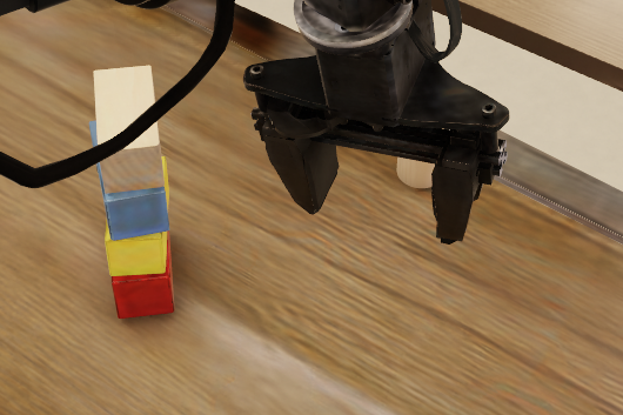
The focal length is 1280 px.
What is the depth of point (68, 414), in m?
0.648
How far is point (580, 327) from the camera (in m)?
0.697
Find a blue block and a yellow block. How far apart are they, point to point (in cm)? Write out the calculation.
Blue block: at (121, 213), depth ~ 63.7 cm
Yellow block: at (145, 255), depth ~ 66.1 cm
Difference across the image ~ 2.4 cm
Depth difference = 66.1 - 63.7 = 2.4 cm
Total distance = sqrt(difference across the image**2 + depth difference**2) = sqrt(2.4**2 + 2.4**2) = 3.4 cm
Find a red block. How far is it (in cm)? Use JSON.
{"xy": [142, 295], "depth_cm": 67.9}
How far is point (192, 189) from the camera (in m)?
0.760
